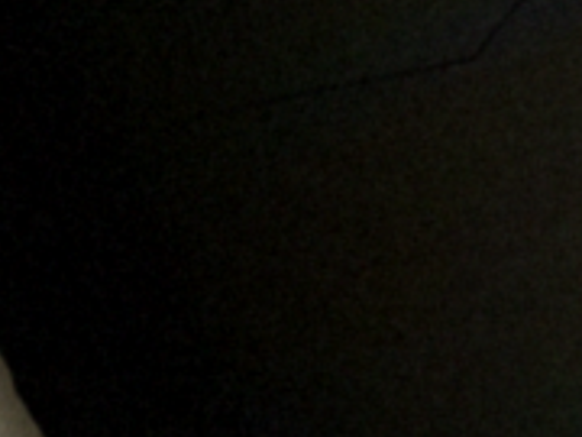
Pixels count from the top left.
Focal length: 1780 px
> Where along the depth axis is the surface at (237, 305), counting from the camera? Roughly is fine.
22 centimeters.
> depth of the surface at (295, 215)
Roughly is fine.
22 centimeters.
> How far is the surface at (66, 280) to the surface at (295, 215)? Roughly is fine.
3 centimeters.
